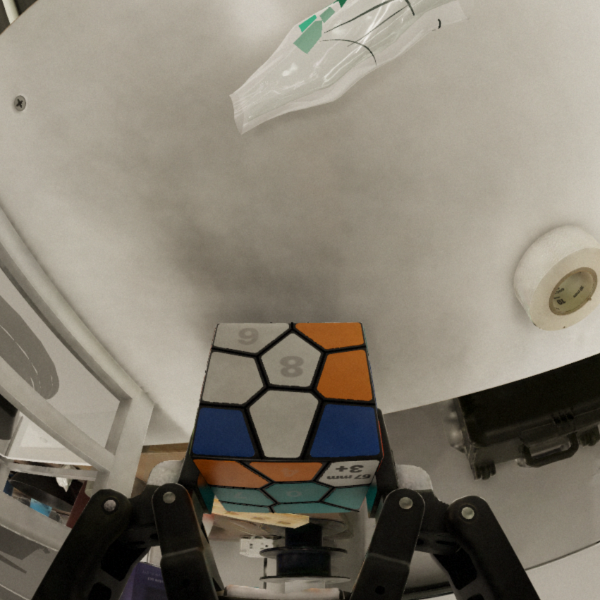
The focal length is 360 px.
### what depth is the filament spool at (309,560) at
629 millimeters

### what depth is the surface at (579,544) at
608 millimeters

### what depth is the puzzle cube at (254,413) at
107 millimeters

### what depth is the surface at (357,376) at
118 millimeters

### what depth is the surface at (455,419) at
1036 millimeters

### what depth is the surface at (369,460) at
96 millimeters

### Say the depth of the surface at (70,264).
160 millimeters

